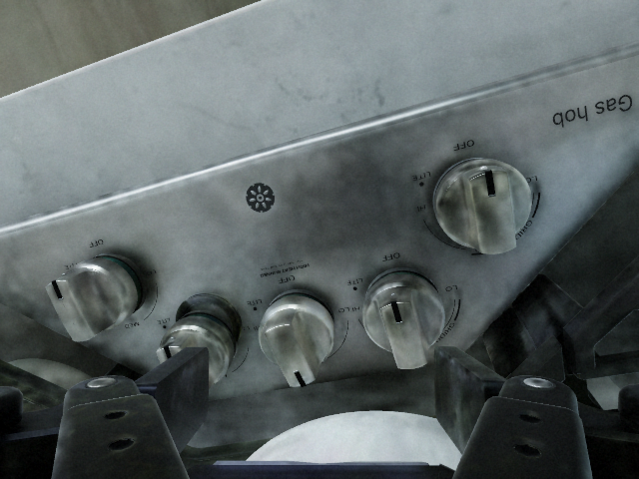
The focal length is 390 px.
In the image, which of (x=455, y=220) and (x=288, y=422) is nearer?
(x=455, y=220)

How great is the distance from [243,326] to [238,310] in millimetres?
11

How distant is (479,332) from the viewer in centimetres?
22.4

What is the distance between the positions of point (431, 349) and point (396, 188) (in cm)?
9.8

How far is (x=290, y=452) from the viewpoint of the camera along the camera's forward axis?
0.600ft

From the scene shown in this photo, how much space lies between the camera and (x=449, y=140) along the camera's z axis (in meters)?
0.198

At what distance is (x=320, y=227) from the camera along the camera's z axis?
219mm

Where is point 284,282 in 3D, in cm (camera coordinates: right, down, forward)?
(-2.1, 2.6, 23.2)

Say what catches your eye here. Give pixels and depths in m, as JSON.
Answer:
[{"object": "stove knob", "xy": [305, 323], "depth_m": 0.210}]

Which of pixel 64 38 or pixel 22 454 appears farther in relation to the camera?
pixel 64 38

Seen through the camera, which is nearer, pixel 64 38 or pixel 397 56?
pixel 397 56

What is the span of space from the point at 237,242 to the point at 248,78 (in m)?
0.090

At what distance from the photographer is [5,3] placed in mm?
1098

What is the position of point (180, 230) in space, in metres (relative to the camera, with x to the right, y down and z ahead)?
(-0.082, -0.006, 0.232)

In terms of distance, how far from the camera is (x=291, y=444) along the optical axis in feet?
0.615

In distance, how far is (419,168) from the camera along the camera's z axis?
0.204 meters

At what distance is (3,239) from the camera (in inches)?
9.84

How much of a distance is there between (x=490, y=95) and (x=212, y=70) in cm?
14.2
